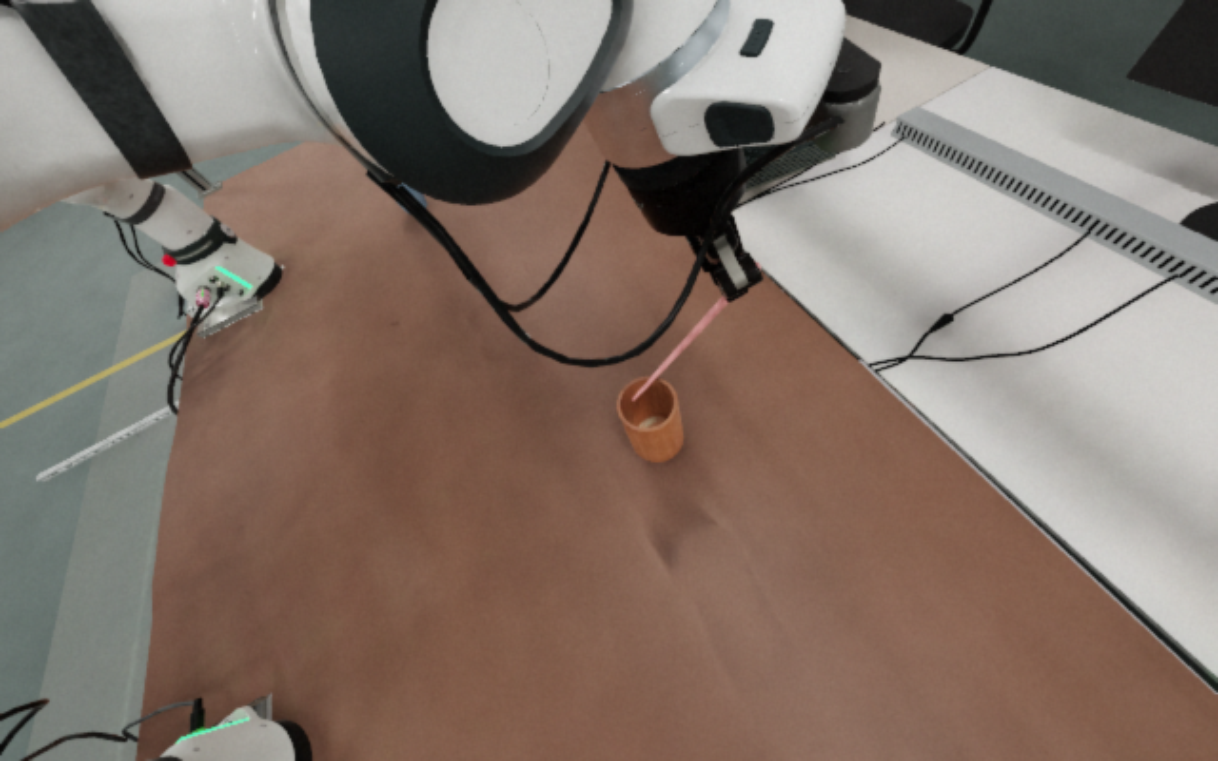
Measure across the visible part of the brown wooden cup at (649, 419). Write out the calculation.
Physical span ≈ 7.5 cm
Opposite edges: (626, 430), (679, 406)
Apparent span = sqrt((679 - 626)^2 + (430 - 406)^2) = 58 px
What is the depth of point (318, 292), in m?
1.006
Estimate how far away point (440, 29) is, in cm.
11.6
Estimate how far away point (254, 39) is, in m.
0.177
